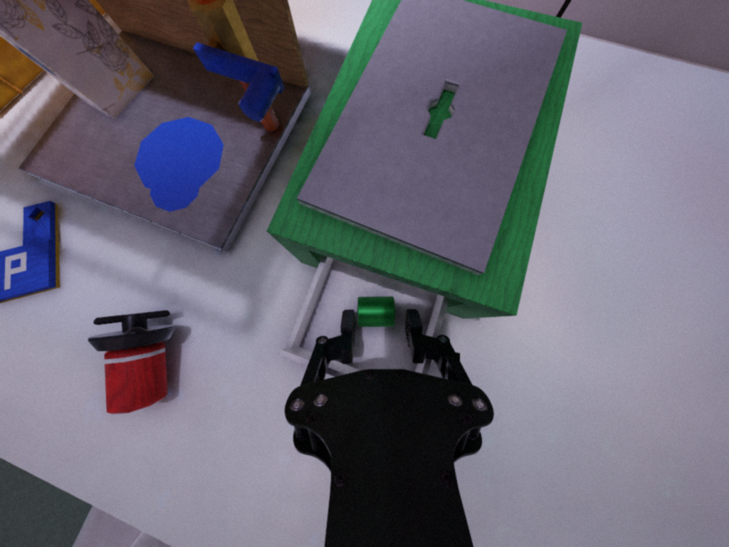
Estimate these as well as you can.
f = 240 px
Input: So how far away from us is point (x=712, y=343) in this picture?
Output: 7.7 inches
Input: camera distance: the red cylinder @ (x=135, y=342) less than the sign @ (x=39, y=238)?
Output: yes
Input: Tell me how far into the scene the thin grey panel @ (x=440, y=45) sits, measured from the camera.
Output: 6.2 inches
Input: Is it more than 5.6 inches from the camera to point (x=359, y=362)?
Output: yes
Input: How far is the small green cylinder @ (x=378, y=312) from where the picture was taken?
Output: 6.8 inches
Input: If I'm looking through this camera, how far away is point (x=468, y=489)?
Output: 7.0 inches
